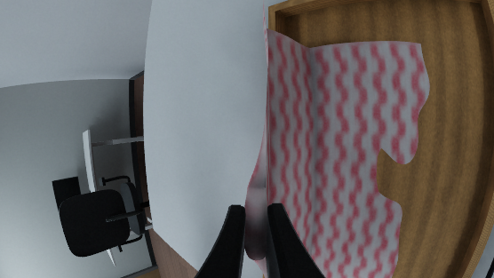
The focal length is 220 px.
* **the wooden tray at (453, 68) ahead of fingertips along the tool axis:** 5.4 centimeters
* **the wooden tray at (453, 68) left-right relation to gripper:** right
